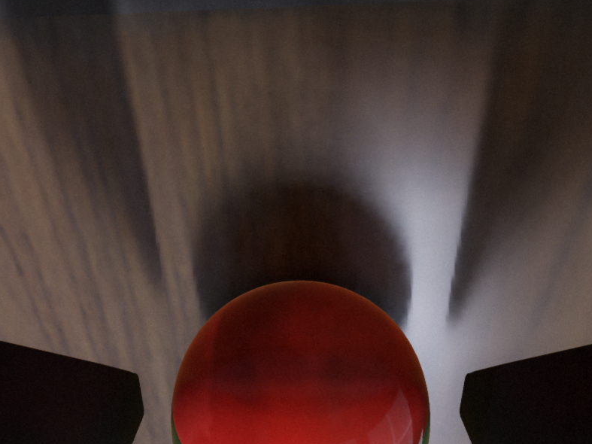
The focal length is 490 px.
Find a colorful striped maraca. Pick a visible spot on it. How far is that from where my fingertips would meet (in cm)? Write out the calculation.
Where the fingertips would meet: at (301, 391), depth ≈ 11.3 cm
Colorful striped maraca: at (305, 397), depth ≈ 8.4 cm
Ahead = object depth - fingertip depth = 8.4 - 11.3 = -2.9 cm
Right of the fingertips ≈ 0.0 cm
Down from the fingertips ≈ -0.7 cm
Distance = √(ahead² + right² + down²) = √((-2.9)² + 0.0² + (-0.7)²) = 3.0 cm
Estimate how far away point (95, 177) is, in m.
0.122
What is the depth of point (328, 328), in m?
0.092
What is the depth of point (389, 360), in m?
0.092
